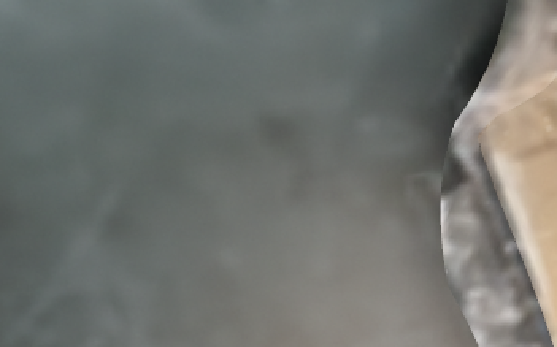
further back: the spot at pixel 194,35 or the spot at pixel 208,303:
spot at pixel 208,303
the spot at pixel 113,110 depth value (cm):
15.8
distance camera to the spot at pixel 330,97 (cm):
16.0
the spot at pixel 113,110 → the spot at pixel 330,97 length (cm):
3.2
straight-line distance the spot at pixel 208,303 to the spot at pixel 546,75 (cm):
6.8
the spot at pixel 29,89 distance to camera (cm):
15.5
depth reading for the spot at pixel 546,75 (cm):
14.6
